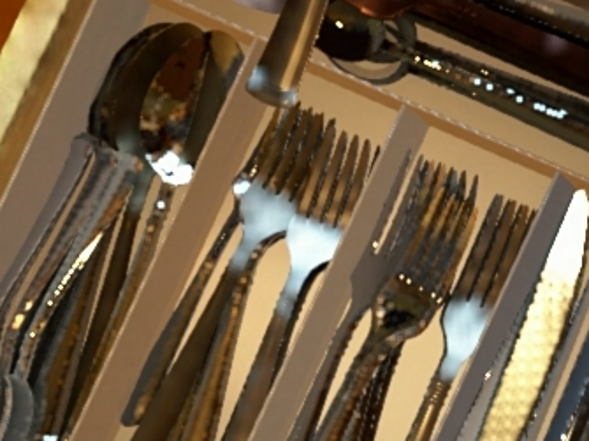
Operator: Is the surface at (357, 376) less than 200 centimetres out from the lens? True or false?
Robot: True.
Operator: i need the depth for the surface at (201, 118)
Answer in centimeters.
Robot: 91.6
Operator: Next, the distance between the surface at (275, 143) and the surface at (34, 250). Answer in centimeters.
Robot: 11.3
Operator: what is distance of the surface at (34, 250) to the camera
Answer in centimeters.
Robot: 91.5
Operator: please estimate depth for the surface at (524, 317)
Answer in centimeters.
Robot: 85.2
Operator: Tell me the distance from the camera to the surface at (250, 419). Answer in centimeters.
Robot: 88.6
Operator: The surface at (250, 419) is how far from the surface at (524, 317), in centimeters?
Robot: 12.4
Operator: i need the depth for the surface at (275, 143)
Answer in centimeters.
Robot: 90.1
